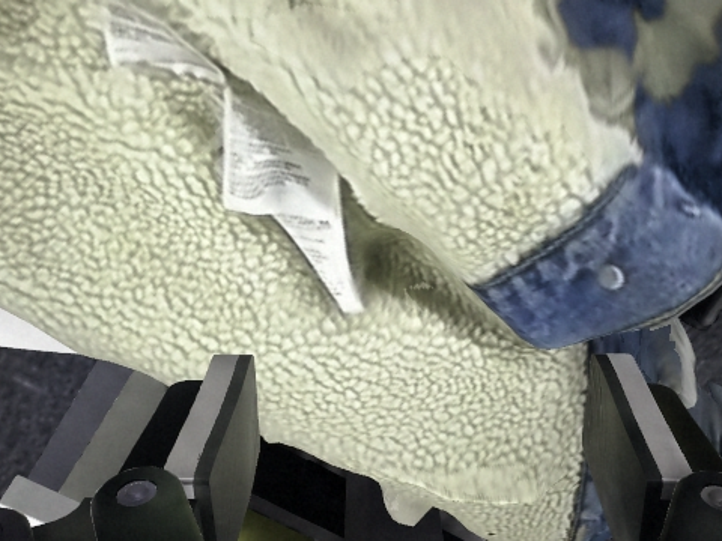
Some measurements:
Q: Looking at this photo, is the point at x=539, y=364 or the point at x=534, y=21 farther from where the picture was taken?
A: the point at x=539, y=364
Q: I'd like to know the distance between the point at x=522, y=48 and the point at x=512, y=251. Give it in centimeters.
A: 6.6 cm
Q: From the camera's point of view, how much farther is the point at x=51, y=373 than the point at x=512, y=251? Give it in centimeters.
A: 101.0 cm
Q: Estimate how far from the lens the point at x=522, y=48 is. Give it in centimeters.
A: 25.3 cm
Q: Distance of the point at x=119, y=248 from the lens? Give it in centimeters.
A: 29.8 cm
Q: Depth of the point at x=106, y=96 from the viewer? Give it in centimeters.
A: 27.8 cm
Q: Estimate the real-world distance between the point at x=119, y=248 and the point at x=534, y=21. Give it in centimeters.
A: 17.1 cm
